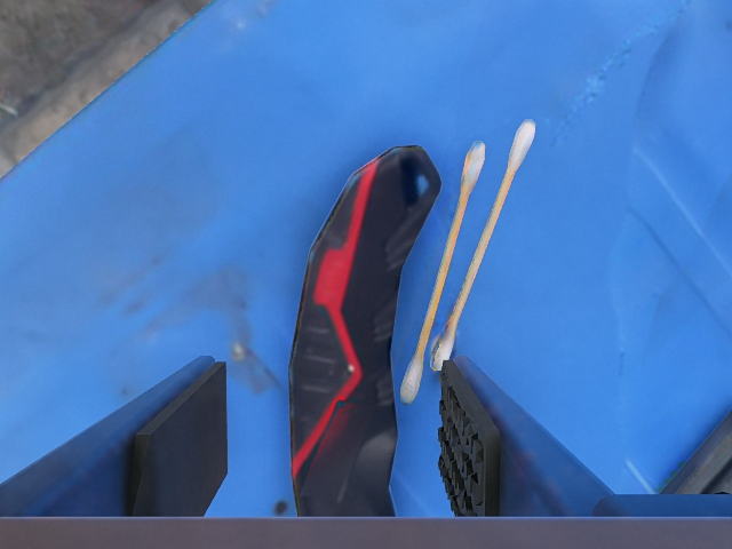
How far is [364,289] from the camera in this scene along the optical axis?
151mm

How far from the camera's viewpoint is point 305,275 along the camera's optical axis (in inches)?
5.82

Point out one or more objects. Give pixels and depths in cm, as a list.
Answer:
- folding utility knife (378,199): 15.0 cm
- cotton swab (415,375): 17.3 cm

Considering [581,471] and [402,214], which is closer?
[581,471]

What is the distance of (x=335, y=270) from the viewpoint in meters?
0.149

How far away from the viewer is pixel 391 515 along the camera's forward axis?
16.0 cm

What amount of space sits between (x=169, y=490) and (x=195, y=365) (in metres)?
0.033

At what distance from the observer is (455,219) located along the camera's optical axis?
0.170 metres

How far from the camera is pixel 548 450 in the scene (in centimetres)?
7.9

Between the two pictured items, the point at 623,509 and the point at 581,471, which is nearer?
the point at 623,509

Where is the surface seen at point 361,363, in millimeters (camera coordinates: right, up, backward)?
(-1, -21, -153)

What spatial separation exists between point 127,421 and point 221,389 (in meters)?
0.042

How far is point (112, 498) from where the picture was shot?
3.21 inches

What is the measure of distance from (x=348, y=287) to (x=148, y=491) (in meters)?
0.072

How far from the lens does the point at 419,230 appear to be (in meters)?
0.154

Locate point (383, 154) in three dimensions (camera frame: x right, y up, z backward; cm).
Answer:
(0.4, 2.8, -15.0)

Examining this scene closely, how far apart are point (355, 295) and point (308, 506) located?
51mm
